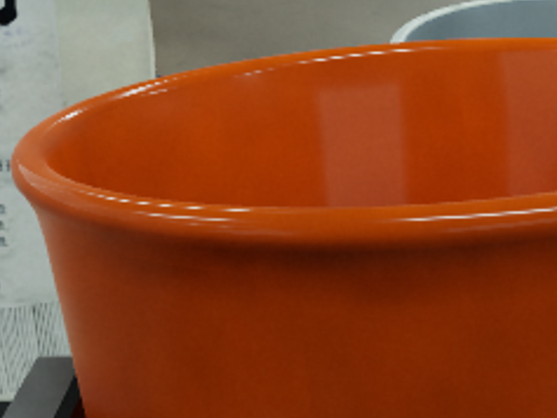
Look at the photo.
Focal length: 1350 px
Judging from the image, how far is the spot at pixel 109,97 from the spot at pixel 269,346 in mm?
54 millimeters.
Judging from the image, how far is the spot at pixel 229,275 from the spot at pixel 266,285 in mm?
3 millimeters.
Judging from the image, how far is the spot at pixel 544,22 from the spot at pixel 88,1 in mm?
99 millimeters.
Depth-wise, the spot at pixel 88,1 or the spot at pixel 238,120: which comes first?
The spot at pixel 238,120.
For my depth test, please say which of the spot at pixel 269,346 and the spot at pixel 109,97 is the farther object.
The spot at pixel 109,97.
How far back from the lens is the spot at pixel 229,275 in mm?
101 millimeters.
